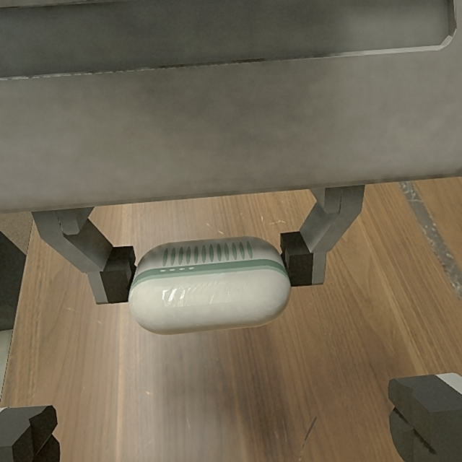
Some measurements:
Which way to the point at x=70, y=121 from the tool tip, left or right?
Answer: Going by the photo, left.
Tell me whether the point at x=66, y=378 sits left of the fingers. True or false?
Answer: true
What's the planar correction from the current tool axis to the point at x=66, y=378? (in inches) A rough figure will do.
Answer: In the gripper's frame, pointing the fingers straight at the point at x=66, y=378 calls for a shift of 6 inches to the left and 4 inches down.
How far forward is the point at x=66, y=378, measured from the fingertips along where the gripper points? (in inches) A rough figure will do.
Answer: 10 inches more.
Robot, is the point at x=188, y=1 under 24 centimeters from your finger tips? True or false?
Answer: true
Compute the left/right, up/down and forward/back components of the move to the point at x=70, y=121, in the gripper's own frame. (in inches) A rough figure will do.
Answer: Move 2 inches to the left, 3 inches up and 1 inch forward.
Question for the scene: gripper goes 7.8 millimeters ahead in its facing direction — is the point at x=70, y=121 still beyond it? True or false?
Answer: true
